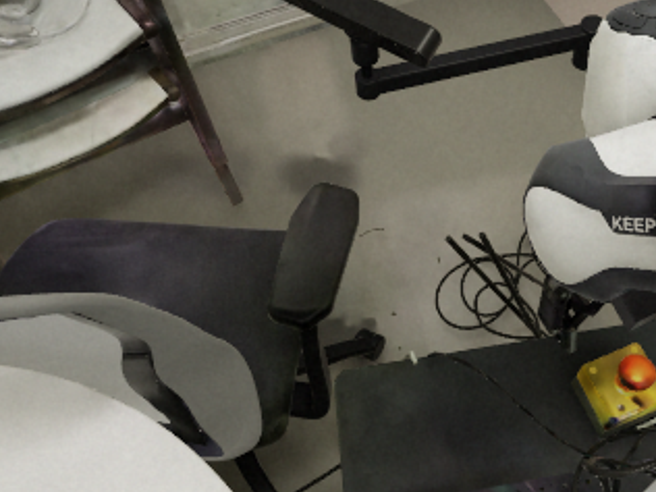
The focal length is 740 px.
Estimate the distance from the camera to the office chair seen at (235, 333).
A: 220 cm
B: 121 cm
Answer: B
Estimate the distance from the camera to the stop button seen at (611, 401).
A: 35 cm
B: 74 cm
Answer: B
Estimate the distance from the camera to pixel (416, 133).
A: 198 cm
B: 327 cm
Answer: A
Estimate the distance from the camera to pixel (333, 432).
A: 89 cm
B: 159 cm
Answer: B
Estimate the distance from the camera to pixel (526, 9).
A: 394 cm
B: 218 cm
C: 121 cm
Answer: B
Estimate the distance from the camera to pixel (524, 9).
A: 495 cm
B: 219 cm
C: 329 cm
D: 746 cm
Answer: B
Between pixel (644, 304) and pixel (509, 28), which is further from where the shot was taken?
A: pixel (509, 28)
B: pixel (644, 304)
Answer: A
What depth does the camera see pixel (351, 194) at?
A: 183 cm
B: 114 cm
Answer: B
